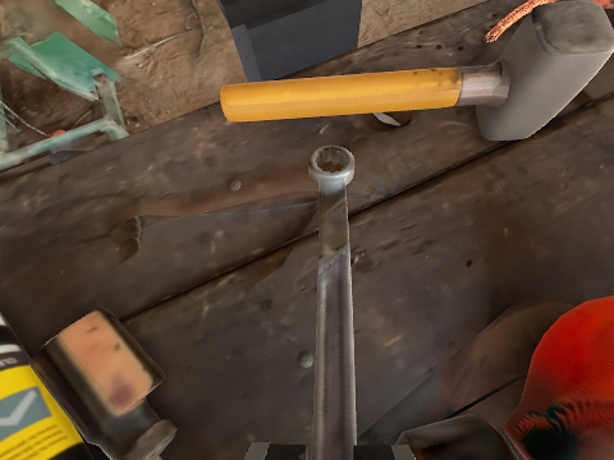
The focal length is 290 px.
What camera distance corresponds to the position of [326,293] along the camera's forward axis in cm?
10.1

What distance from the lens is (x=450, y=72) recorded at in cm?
20.9

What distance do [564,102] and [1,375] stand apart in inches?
16.32

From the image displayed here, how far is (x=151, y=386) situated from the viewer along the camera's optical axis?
19.9 cm

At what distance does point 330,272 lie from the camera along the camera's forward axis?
0.345 ft

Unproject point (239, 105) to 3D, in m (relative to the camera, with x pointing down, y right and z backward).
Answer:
(-0.098, -0.050, -0.232)

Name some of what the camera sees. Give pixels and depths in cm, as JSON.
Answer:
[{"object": "yellow handled grey hammer", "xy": [534, 79], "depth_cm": 18.3}, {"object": "thin metal spanner", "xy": [339, 415], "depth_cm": 8.1}]

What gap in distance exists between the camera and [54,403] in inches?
7.89

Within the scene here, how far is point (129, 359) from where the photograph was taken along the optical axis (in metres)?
0.20

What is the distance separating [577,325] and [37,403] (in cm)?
33.1

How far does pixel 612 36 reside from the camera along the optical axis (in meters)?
0.16

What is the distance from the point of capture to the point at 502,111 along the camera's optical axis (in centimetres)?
21.6

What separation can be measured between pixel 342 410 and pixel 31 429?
20.3cm

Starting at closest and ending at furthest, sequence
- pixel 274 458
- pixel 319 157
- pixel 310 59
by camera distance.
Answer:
pixel 274 458, pixel 319 157, pixel 310 59

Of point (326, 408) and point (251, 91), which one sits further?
point (251, 91)

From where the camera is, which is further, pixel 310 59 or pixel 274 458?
pixel 310 59

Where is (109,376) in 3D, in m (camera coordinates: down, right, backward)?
(0.095, -0.126, -0.200)

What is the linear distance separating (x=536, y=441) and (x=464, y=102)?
0.737 feet
